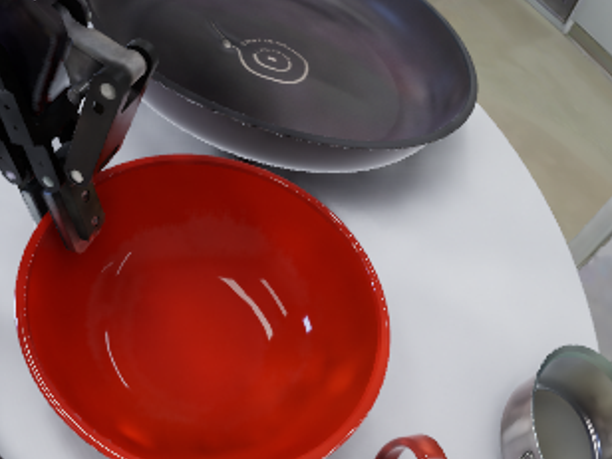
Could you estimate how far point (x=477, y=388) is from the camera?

320 millimetres

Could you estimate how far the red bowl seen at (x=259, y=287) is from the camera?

294 millimetres

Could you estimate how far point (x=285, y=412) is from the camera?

251 millimetres

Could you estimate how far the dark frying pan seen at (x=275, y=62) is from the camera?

438 millimetres

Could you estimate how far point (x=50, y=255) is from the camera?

225 millimetres

